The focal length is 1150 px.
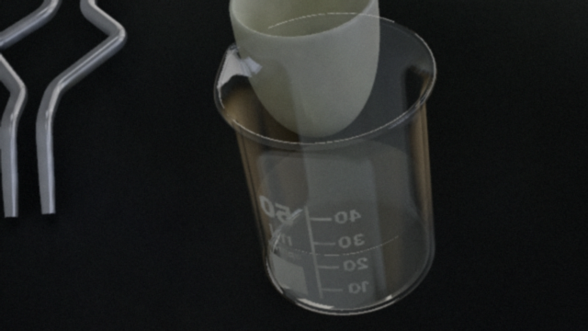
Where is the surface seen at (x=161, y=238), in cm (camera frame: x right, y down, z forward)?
(-3.7, 2.0, 32.1)

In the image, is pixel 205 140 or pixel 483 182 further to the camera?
pixel 205 140

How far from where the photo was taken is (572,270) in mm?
292

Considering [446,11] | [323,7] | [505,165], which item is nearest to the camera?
[505,165]

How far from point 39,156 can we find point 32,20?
0.069 metres

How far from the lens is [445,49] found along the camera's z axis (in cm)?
37.1

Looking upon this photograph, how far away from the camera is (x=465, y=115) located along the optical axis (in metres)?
0.345

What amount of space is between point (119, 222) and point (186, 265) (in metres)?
0.029

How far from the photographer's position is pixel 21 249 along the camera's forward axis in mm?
326

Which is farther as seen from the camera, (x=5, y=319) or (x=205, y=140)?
(x=205, y=140)

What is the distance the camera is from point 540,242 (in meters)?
0.301

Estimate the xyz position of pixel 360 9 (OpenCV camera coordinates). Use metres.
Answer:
(0.020, -0.046, 0.339)

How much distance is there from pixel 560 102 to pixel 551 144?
20 mm

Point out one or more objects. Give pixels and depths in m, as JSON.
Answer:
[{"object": "clear glass beaker", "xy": [326, 107], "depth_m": 0.301}]

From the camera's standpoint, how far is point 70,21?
0.415m

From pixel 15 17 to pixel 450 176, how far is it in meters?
0.185

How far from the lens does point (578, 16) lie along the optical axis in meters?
0.375

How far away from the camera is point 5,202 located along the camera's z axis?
0.333 m
